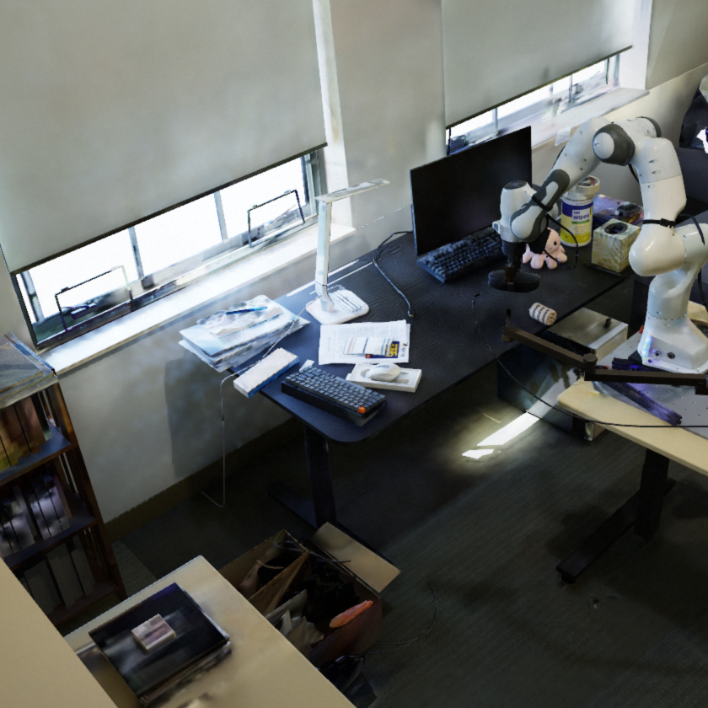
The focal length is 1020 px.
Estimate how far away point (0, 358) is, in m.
2.844
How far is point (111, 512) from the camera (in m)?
3.613
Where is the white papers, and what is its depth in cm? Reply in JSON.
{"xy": [333, 338], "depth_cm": 329.2}
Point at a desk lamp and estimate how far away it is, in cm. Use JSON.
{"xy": [320, 308], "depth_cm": 342.6}
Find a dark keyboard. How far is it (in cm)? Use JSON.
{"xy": [341, 399], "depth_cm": 294.3}
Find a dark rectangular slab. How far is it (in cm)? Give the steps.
Location: (138, 671)
Opposite edges: (113, 665), (200, 611)
Size in pixels = √((200 - 113)² + (665 - 611)²) = 102 px
Real size ≈ 22.2 cm
Depth = focal length · real size / size in pixels = 1020 · 22.2 / 102 = 222.0 cm
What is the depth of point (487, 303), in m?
3.390
